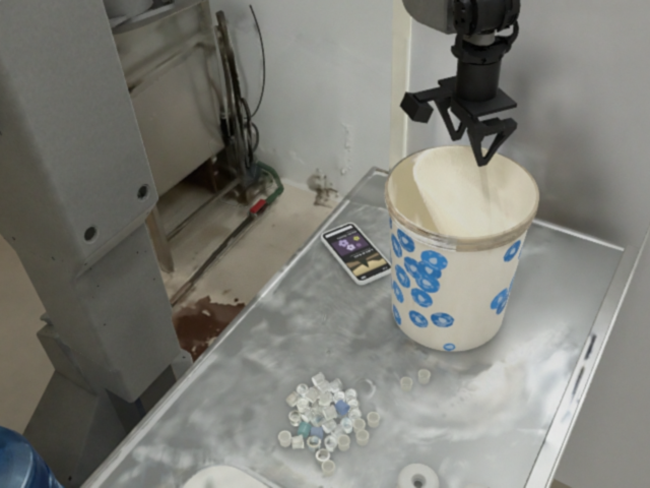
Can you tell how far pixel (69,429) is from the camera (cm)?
Somewhere near 162.1 cm.

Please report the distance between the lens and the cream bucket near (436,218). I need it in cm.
It's roughly 117.1 cm from the lens.

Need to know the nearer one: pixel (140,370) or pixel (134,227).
Looks like pixel (134,227).

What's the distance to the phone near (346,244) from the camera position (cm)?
The phone near (346,244) sits about 130.9 cm away.

